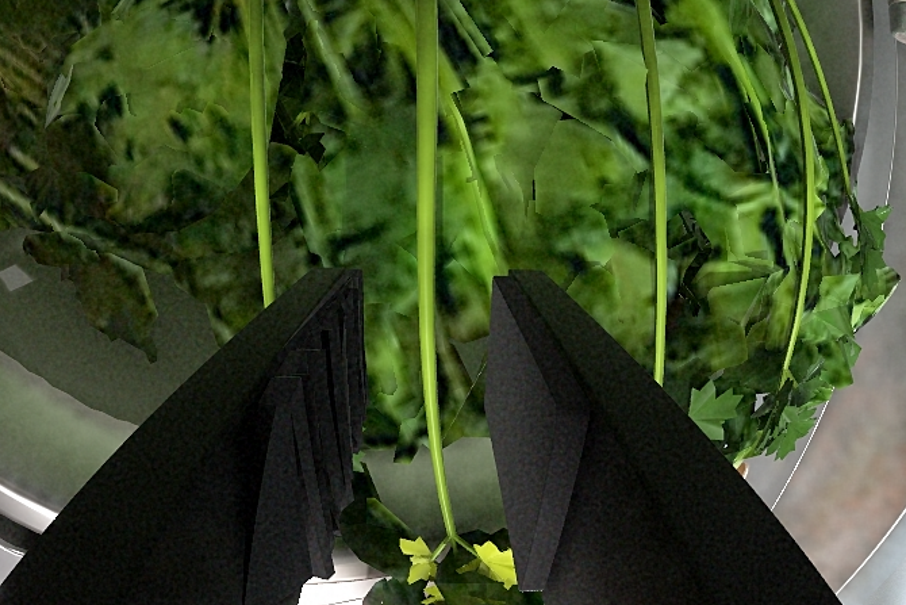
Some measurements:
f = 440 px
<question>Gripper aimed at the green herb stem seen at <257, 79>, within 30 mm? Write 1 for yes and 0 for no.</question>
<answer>0</answer>
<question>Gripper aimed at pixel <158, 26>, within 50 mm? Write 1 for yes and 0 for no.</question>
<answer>0</answer>
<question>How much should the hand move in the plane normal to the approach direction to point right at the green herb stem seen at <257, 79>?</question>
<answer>36 mm left, 53 mm up</answer>
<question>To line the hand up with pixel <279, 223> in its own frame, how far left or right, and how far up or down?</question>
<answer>41 mm left, 18 mm up</answer>
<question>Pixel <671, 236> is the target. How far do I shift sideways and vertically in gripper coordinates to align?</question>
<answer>63 mm right, 18 mm up</answer>
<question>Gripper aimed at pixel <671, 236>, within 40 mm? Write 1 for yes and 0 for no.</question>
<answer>0</answer>
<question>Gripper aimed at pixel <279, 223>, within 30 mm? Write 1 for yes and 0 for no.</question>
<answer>0</answer>
